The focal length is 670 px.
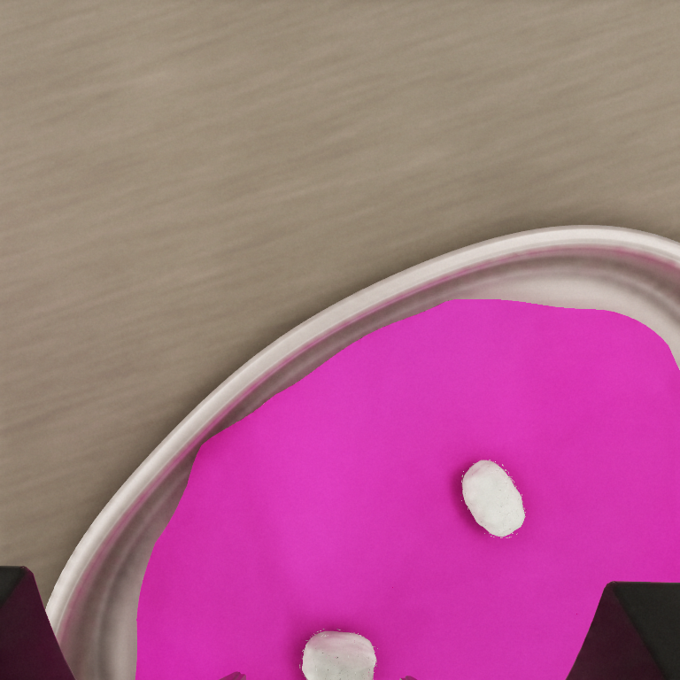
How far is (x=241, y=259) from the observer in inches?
6.70

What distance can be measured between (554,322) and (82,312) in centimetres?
12.0

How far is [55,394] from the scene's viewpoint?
0.17 meters

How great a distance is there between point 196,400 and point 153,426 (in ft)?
0.04

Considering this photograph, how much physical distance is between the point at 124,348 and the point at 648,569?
146 mm

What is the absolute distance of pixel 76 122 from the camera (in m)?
0.17

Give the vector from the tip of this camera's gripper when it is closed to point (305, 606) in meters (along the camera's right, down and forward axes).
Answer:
(-0.005, -0.010, 0.022)

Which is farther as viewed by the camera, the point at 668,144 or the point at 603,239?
the point at 668,144

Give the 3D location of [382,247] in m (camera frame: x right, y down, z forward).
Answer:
(0.011, -0.024, 0.171)

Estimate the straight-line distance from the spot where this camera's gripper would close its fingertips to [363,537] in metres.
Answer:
0.04

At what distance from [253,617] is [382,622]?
33 mm

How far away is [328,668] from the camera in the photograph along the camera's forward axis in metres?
0.16

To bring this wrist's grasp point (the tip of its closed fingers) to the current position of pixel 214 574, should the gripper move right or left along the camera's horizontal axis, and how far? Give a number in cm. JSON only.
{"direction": "left", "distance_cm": 2.8}

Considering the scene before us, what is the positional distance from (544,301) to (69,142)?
0.418 feet

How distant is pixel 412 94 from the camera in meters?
0.17

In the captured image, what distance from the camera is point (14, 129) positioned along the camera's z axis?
16.8cm

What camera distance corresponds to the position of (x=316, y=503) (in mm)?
168

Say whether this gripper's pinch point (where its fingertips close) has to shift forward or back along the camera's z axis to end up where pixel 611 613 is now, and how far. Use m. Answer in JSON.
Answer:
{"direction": "back", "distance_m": 0.099}

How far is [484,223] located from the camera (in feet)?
0.56

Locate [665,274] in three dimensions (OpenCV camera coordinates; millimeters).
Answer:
(79, -16, 162)

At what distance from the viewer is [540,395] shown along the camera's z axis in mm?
169

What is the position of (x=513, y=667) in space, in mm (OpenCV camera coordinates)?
(44, 84, 170)

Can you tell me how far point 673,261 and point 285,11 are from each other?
4.45 inches
